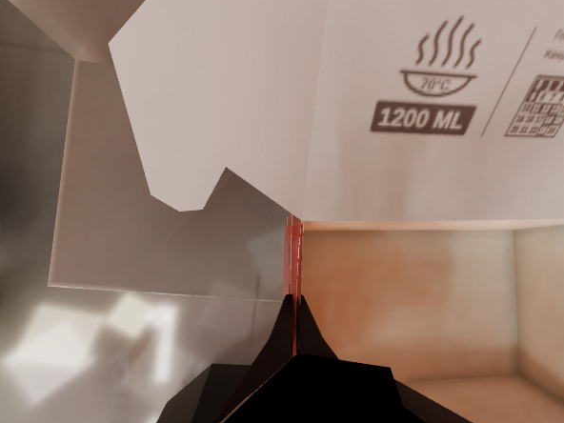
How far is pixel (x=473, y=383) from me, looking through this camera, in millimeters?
185

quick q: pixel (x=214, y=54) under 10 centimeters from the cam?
Yes.

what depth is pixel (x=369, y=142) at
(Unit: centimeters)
9.8

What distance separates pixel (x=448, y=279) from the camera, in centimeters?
19.4

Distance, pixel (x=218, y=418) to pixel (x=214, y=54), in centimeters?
9.3

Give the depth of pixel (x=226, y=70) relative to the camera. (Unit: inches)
3.2

